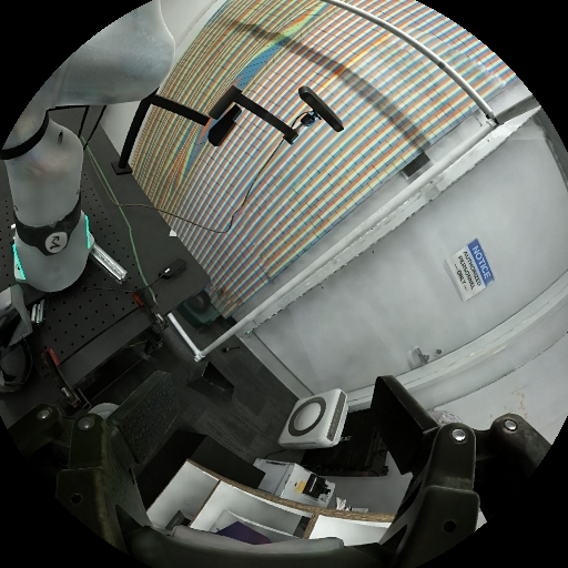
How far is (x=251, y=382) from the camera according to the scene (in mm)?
1408

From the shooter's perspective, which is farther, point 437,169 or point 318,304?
point 318,304

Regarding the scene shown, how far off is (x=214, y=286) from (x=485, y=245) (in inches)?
63.30

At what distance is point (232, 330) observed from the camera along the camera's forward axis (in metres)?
1.01

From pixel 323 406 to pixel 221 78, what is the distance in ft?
6.69

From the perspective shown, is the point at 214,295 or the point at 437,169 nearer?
the point at 437,169

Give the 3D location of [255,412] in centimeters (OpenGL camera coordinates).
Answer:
(-19.4, -87.7, -128.9)

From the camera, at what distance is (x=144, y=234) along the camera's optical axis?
454 millimetres

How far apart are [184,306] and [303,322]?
769 mm

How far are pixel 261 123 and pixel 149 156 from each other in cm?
97.7

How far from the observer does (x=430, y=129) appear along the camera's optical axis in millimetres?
539

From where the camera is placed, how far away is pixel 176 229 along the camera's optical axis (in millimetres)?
1309

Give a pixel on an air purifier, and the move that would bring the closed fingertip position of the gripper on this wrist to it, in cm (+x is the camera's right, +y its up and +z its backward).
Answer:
(331, 407), offset (29.3, -71.0, -105.6)

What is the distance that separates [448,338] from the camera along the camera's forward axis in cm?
100.1

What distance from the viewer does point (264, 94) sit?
28.71 inches

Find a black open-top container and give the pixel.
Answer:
(202, 382)

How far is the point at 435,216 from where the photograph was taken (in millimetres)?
813

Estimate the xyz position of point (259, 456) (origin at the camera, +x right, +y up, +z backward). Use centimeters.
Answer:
(-16.4, -113.4, -109.4)
